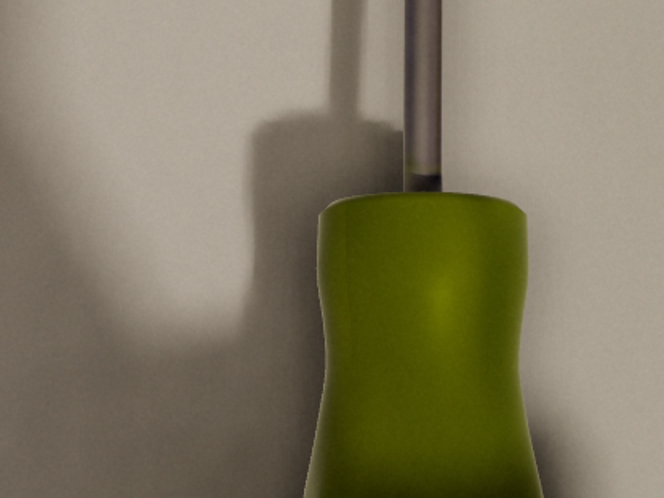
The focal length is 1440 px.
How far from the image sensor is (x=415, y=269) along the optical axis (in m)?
0.103

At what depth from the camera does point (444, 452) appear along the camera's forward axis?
0.331 ft

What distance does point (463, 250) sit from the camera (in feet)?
0.339

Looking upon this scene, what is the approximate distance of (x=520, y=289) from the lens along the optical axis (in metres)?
0.107

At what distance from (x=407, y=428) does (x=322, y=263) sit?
1.5 cm

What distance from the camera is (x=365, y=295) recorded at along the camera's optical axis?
0.104 metres

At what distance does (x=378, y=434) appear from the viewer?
102 mm

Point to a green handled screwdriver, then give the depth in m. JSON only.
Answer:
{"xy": [437, 349], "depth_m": 0.103}

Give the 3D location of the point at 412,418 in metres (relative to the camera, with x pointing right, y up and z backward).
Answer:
(0.006, -0.012, -0.102)

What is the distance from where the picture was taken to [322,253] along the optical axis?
0.356ft

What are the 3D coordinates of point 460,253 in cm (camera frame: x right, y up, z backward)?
(0.9, 0.0, -10.3)

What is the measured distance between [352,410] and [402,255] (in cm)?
1.2

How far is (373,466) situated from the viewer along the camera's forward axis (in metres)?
0.102
